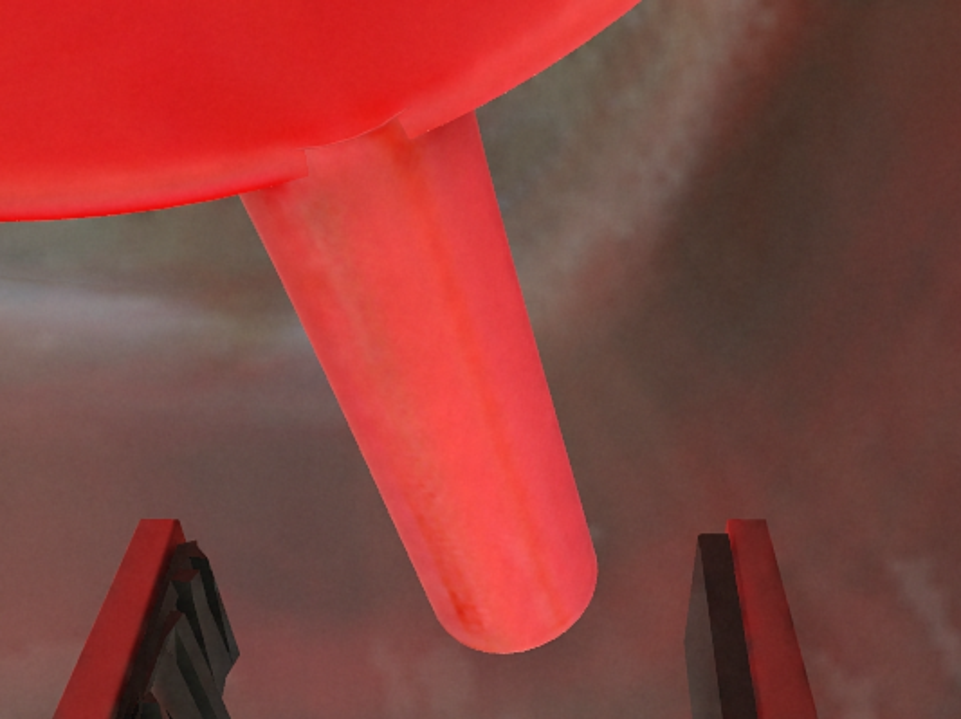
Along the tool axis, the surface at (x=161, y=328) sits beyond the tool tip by one hundred twenty-three millimetres.
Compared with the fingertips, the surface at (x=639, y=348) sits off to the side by thirty-one millimetres to the right.
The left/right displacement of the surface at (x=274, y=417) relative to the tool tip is fifty-six millimetres to the left.
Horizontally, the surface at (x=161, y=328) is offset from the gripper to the left.
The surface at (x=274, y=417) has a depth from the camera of two hundred sixty-two millimetres.
